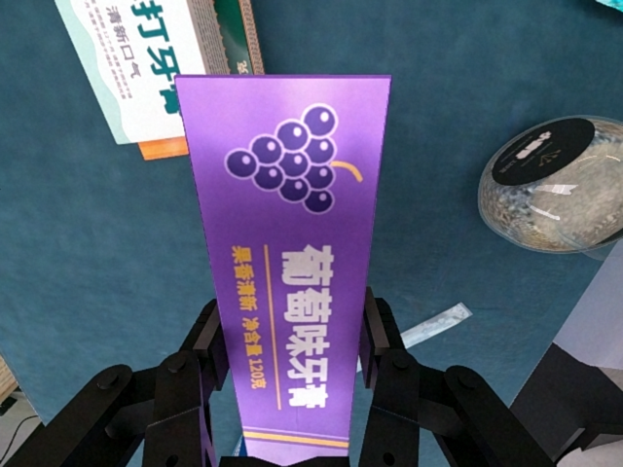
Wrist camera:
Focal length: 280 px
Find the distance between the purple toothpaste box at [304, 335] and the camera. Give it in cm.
Approximately 10.7 cm
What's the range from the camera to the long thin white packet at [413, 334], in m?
Approximately 0.321 m
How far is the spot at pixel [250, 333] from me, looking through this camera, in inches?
Approximately 4.1 in
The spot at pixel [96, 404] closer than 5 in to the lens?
Yes
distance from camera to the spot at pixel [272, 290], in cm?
Approximately 9.7 cm
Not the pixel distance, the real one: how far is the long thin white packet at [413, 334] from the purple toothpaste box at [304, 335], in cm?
Approximately 25.8 cm
